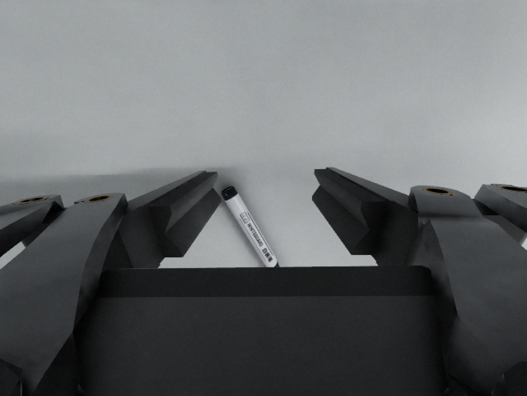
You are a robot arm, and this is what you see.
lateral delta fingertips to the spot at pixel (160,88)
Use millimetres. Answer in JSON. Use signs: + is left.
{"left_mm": 88}
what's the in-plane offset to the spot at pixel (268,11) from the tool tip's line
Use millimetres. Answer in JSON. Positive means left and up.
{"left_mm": -1, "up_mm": 127}
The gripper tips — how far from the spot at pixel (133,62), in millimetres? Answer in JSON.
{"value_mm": 140}
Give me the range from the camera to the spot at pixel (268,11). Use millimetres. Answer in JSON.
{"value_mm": 133}
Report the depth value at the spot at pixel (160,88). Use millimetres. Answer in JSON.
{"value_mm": 133}
